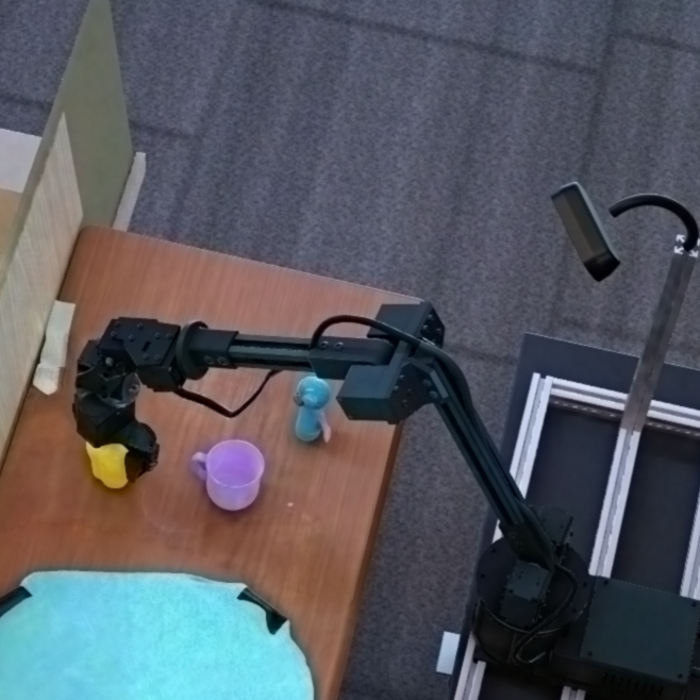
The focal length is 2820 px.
Prompt: Is the spot at pixel [213, 155] at a shallower depth than the purple cup seen at [229, 483]?
Response: No.

Prompt: The spot at pixel [342, 394] or the spot at pixel [523, 168], which one's closer?
Response: The nearer one is the spot at pixel [342, 394].

Prompt: Say the depth of the spot at pixel [25, 414].
Response: It's roughly 2.58 metres from the lens.

